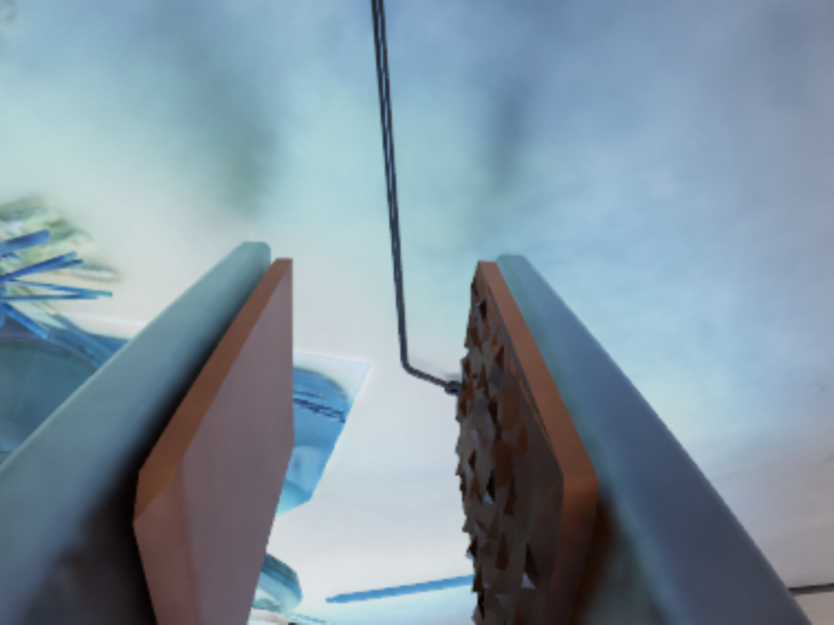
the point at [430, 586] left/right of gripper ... Right.
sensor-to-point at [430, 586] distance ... 9 in.
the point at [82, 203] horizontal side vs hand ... Left.
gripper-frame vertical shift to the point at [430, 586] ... Down by 5 in.
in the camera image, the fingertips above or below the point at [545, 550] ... Above.
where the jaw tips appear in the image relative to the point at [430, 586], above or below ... Above.
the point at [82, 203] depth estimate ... 3 in.
